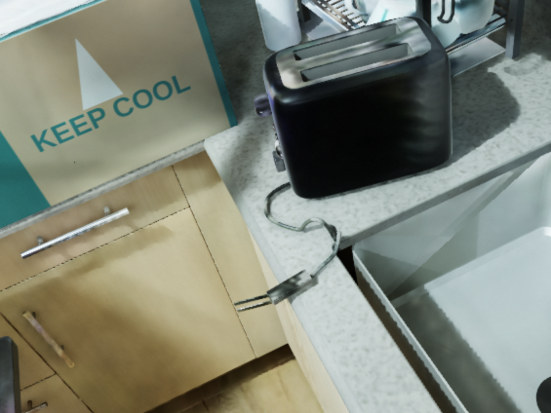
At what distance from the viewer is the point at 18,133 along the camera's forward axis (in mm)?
948

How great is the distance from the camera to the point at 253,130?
108.6 centimetres

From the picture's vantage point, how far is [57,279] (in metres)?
1.20

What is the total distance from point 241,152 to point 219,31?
0.40 meters

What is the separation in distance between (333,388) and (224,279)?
16.14 inches

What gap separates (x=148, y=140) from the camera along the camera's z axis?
1049mm

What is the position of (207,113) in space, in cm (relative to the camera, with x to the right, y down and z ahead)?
(-11.6, -15.8, 106.2)

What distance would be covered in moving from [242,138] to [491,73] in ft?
1.43

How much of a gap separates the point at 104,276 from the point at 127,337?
0.21 metres

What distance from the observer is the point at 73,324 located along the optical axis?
4.252 feet

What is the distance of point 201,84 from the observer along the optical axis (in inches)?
40.20

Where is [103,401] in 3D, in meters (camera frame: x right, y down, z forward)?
(-0.413, 0.470, 1.499)

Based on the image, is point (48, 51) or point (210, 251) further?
point (210, 251)

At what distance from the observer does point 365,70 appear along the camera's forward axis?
817 millimetres

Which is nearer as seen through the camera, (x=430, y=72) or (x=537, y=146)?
(x=430, y=72)

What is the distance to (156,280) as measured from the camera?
1309 mm

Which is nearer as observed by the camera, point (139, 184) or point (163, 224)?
point (139, 184)
